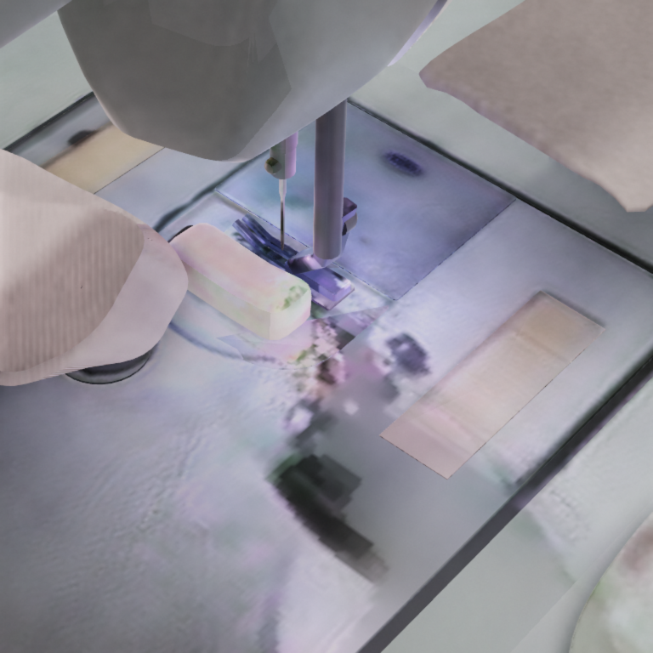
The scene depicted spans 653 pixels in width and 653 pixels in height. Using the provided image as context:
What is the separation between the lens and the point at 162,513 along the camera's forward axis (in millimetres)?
390

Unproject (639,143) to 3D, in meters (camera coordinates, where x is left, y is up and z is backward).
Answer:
(-0.073, 0.043, -0.400)

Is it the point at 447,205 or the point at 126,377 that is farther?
the point at 447,205

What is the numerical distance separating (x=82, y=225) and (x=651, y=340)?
14.4 cm

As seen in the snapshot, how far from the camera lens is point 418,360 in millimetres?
424

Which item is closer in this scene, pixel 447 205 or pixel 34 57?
pixel 447 205

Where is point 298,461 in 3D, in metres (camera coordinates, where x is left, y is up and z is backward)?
(0.006, -0.032, -0.402)

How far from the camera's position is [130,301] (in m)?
0.38

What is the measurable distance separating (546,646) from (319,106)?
0.413 ft

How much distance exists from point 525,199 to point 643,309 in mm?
50

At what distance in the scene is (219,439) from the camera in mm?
406

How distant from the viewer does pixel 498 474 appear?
400 millimetres

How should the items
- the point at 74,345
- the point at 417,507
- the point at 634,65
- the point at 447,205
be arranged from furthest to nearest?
the point at 447,205, the point at 634,65, the point at 417,507, the point at 74,345

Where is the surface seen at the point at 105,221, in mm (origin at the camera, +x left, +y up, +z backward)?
(52, 25, -405)

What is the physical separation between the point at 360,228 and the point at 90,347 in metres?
0.11

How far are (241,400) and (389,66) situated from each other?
13.7 centimetres

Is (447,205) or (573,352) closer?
(573,352)

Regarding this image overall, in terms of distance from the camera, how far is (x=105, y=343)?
0.37 m

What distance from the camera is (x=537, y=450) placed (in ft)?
1.33

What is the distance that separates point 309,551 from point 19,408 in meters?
0.08

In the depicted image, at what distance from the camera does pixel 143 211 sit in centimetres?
45.9

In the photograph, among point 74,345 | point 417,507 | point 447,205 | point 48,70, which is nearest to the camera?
point 74,345

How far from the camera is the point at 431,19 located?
1.227 ft
